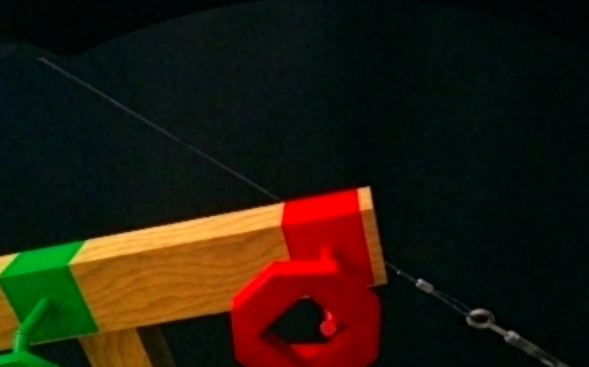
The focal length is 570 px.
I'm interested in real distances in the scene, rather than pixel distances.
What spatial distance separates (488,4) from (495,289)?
1.257 feet

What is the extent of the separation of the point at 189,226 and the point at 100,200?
139mm

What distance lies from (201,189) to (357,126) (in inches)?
3.93

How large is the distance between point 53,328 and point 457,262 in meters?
0.239

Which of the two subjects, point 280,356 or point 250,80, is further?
point 250,80

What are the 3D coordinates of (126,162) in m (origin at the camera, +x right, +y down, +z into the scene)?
(-0.098, -0.012, 0.340)

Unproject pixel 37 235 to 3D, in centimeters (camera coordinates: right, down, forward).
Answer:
(-15.8, 3.2, 36.0)

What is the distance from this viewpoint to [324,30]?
1.013 ft

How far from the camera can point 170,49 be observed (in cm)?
31.5

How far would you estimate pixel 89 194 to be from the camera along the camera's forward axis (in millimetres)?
349

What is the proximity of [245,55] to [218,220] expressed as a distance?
119mm

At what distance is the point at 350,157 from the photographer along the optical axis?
0.336 meters

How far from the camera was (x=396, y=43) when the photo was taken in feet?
1.019

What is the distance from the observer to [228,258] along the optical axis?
0.221m

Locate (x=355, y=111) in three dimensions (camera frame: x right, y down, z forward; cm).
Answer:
(3.5, -4.1, 32.5)

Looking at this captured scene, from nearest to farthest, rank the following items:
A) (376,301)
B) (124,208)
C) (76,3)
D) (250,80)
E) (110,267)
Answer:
(76,3), (376,301), (110,267), (250,80), (124,208)

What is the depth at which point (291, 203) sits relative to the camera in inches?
9.06

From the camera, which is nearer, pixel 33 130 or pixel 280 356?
pixel 280 356

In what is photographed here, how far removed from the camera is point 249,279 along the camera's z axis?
22.4 cm

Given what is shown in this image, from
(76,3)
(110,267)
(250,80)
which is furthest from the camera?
(250,80)

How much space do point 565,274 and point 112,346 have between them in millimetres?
282

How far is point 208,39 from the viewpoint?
1.024 ft
